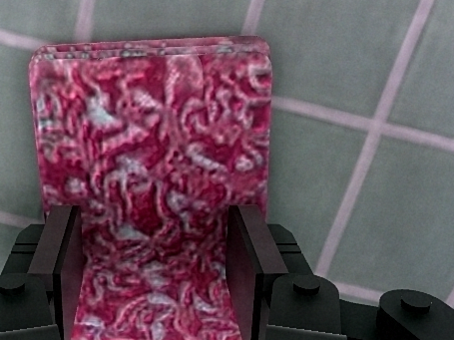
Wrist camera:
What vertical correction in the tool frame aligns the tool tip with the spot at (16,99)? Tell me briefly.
Go 3.5 cm up.
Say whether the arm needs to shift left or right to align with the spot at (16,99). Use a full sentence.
Aligning the TCP with the spot at (16,99) requires a shift to the left.
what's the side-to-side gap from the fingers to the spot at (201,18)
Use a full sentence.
The TCP must translate sideways to align with the spot at (201,18), by 1.1 cm to the right.
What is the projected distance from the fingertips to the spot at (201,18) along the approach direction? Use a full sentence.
The spot at (201,18) lies ahead of the gripper tips, along the gripper axis, by 1.5 cm.
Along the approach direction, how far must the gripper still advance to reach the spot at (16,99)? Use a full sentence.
Along the gripper's pointing direction, the spot at (16,99) lies ahead of the fingertips by 1.4 cm.
